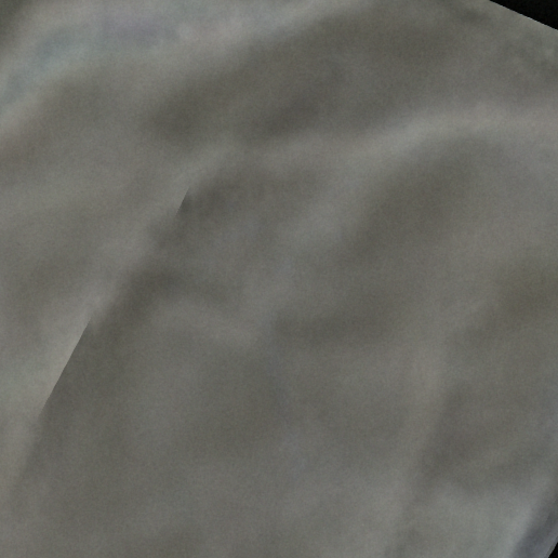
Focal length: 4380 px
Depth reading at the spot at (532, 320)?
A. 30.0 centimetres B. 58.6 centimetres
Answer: B. 58.6 centimetres
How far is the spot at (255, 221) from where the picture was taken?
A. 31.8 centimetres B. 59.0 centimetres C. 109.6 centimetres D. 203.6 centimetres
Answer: B. 59.0 centimetres
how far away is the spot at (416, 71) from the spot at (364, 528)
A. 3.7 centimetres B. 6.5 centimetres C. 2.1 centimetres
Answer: B. 6.5 centimetres
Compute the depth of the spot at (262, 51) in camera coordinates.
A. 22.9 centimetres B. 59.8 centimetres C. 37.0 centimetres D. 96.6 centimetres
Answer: B. 59.8 centimetres
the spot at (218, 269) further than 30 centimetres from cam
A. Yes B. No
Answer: A. Yes
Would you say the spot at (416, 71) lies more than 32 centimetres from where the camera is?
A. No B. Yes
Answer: B. Yes
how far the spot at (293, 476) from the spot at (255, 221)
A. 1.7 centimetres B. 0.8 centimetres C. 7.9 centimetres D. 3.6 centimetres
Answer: D. 3.6 centimetres
